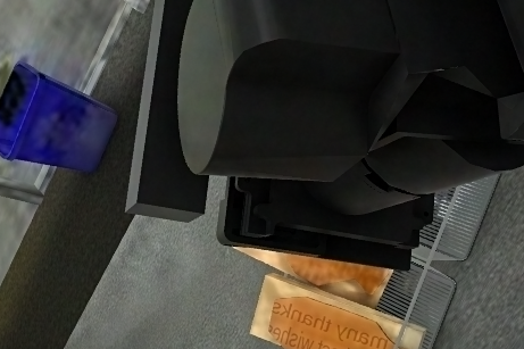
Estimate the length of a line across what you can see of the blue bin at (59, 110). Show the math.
Actual span: about 26.5 cm
Edge pixels: (34, 162), (69, 86)
Span in pixels = sqrt((69 - 34)^2 + (162 - 86)^2) = 84 px
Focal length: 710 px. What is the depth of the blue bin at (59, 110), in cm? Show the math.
Distance from the camera = focal length * actual span / span in pixels = 710 * 26.5 / 84 = 224.0 cm
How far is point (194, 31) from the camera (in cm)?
22.4
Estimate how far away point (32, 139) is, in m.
2.20
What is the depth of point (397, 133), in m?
0.22
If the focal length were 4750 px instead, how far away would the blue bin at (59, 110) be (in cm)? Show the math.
Distance from the camera = focal length * actual span / span in pixels = 4750 * 26.5 / 84 = 1498.5 cm
